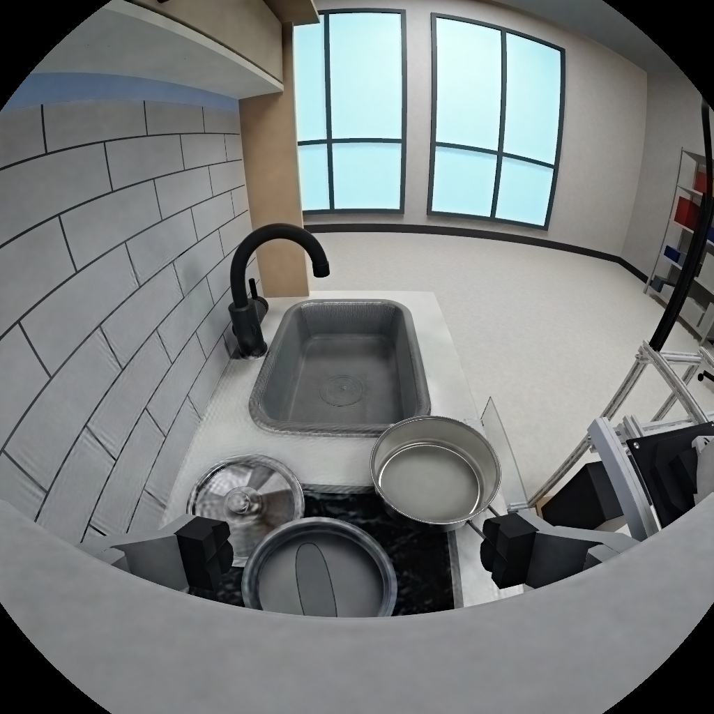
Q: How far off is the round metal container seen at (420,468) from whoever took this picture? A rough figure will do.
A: Approx. 23 cm.
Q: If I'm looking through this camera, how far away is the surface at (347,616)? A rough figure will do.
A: Approx. 9 cm.
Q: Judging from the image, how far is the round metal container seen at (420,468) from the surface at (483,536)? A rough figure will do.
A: Approx. 8 cm.
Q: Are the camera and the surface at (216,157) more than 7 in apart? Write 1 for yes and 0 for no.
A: 1
